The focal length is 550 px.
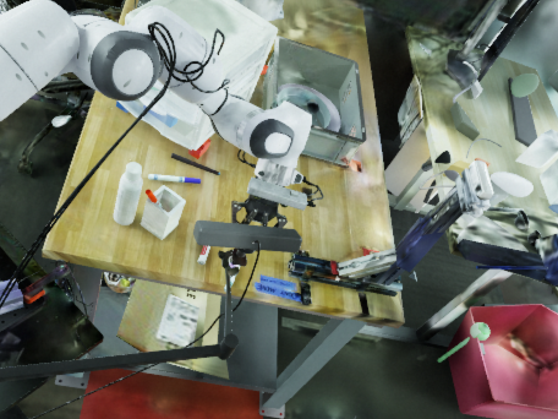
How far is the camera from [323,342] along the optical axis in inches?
61.45

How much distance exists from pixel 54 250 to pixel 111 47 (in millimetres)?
575

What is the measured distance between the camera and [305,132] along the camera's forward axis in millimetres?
1237

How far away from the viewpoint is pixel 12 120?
2357 mm

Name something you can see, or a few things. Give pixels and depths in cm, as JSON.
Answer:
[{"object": "white box", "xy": [156, 222], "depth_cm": 129.2}, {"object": "white spray can", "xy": [125, 194], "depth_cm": 122.6}]

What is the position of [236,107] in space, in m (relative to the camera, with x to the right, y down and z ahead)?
(-0.092, -0.220, 1.205)

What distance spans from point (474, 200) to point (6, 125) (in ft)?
6.553

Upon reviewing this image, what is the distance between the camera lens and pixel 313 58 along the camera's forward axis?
187.7 cm

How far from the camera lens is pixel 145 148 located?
148.9 centimetres

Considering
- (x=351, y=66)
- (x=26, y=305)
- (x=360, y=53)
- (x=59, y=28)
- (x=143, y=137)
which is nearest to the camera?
(x=59, y=28)

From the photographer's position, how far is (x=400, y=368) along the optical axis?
7.429ft

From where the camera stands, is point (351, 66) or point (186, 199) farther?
point (351, 66)

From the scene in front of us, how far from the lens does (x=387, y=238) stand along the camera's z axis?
1.600 m

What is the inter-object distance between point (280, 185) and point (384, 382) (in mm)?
1264

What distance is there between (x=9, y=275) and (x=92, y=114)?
0.557 meters

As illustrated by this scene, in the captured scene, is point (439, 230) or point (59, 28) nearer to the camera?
point (59, 28)

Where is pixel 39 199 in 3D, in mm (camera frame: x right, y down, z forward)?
(-949, -41, 2162)

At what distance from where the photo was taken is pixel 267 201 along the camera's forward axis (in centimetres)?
127.1
